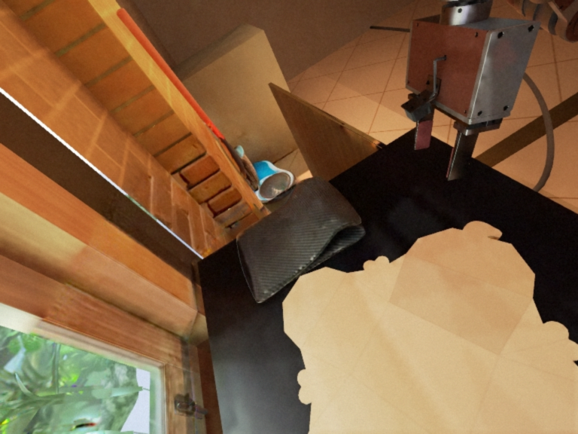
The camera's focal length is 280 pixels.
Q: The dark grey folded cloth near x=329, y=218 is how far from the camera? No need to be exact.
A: 0.51 meters
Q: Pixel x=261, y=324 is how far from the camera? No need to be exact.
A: 0.45 meters
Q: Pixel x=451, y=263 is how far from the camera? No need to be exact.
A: 0.35 meters
